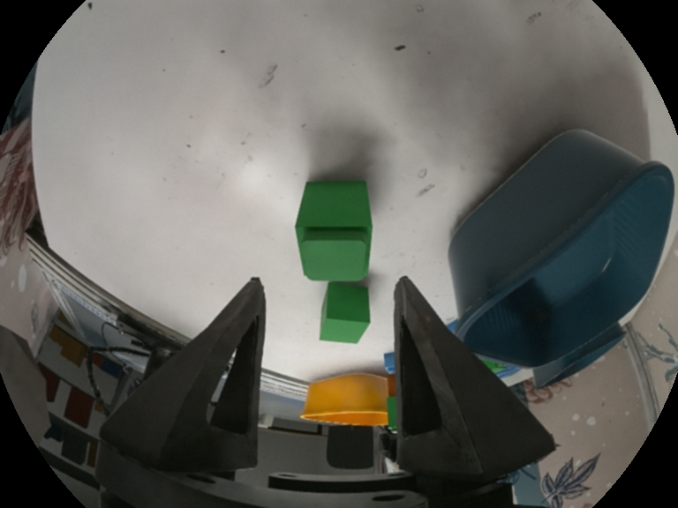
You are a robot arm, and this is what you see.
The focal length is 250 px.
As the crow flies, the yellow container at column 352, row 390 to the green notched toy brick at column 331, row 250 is 29 centimeters.
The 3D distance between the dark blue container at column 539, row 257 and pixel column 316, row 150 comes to 11 centimeters.
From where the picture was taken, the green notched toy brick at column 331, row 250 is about 10 centimeters away.
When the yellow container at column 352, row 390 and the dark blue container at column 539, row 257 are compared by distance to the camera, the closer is the dark blue container.
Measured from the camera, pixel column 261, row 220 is 15 centimeters away.
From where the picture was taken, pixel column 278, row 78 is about 9 centimeters away.
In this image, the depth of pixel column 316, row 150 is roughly 11 centimeters.
